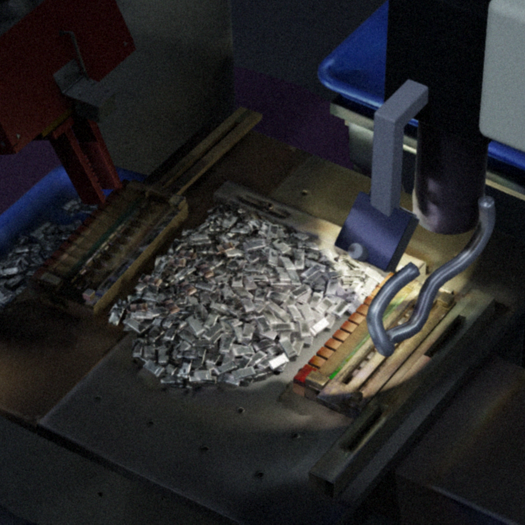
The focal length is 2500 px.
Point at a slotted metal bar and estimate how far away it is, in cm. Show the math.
Location: (443, 341)
Edge pixels: (388, 380), (415, 403)
Apparent size = √((415 − 388)² + (403 − 380)²) = 35 px
Actual size ≈ 2.8 cm
Depth = focal length × actual size ÷ apparent size = 2500 × 2.8 ÷ 35 = 200.0 cm
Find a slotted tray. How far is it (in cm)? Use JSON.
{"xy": [129, 209], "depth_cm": 207.5}
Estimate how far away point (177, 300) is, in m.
1.997
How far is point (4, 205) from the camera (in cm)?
280.5
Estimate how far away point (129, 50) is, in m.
2.013
